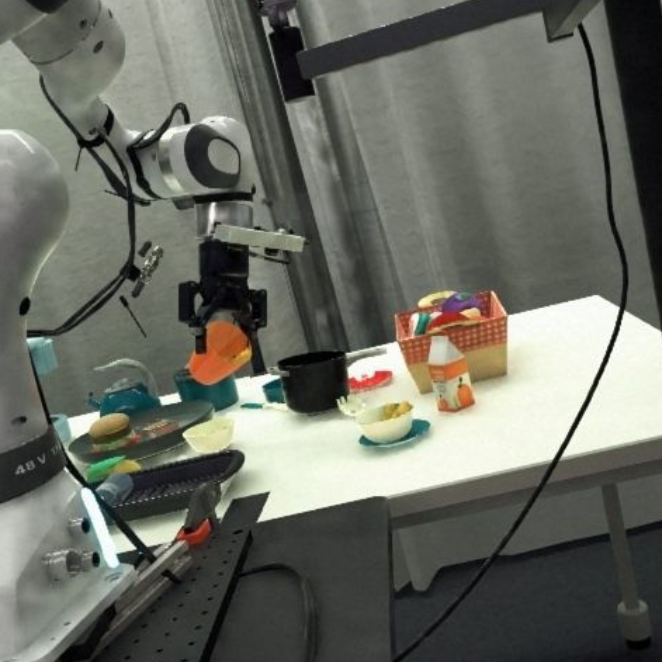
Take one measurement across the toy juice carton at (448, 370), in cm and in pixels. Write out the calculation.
Real size ≈ 11.0 cm
Edge pixels: (440, 336), (458, 411)
Apparent size = √((458 - 440)² + (411 - 336)²) = 77 px
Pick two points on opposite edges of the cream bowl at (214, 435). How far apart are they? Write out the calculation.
Real size ≈ 7.0 cm
Edge pixels: (189, 444), (234, 429)
Apparent size = √((234 - 189)² + (444 - 429)²) = 47 px
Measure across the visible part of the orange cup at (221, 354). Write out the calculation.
Real size ≈ 9.9 cm
Edge pixels: (204, 384), (237, 327)
Apparent size = √((237 - 204)² + (384 - 327)²) = 66 px
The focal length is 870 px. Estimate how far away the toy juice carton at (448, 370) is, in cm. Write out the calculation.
Depth = focal length · real size / apparent size = 870 · 11.0 / 77 = 124.3 cm
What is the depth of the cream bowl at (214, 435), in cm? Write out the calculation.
Depth = focal length · real size / apparent size = 870 · 7.0 / 47 = 129.6 cm
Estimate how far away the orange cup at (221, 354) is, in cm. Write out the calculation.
Depth = focal length · real size / apparent size = 870 · 9.9 / 66 = 130.5 cm
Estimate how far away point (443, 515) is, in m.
1.044
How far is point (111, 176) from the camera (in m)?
1.236
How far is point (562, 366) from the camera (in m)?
1.350
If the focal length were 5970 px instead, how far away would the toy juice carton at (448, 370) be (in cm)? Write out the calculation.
Depth = focal length · real size / apparent size = 5970 · 11.0 / 77 = 852.9 cm
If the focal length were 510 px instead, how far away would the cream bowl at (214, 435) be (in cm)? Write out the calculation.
Depth = focal length · real size / apparent size = 510 · 7.0 / 47 = 76.0 cm
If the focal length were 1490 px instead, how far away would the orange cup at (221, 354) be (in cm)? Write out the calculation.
Depth = focal length · real size / apparent size = 1490 · 9.9 / 66 = 223.5 cm
